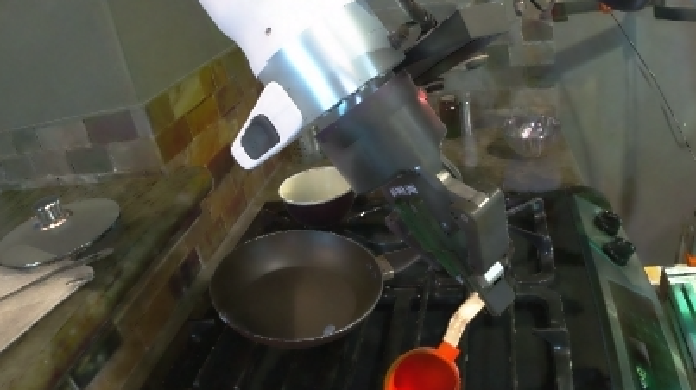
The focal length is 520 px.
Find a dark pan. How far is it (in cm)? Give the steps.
Position in the image: (291, 289)
Edge pixels: (209, 289), (382, 289)
Span in pixels = 382 - 209 = 173 px
True span ≈ 20.1 cm
Depth = focal length · true span / span in pixels = 520 · 20.1 / 173 = 60.4 cm
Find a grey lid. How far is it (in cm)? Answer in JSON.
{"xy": [66, 235], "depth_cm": 60.2}
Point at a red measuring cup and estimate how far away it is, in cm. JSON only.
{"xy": [436, 375], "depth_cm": 36.0}
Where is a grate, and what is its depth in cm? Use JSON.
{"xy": [396, 342], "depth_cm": 56.5}
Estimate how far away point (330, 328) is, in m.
0.564
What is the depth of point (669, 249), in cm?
111.9
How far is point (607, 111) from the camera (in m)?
1.017
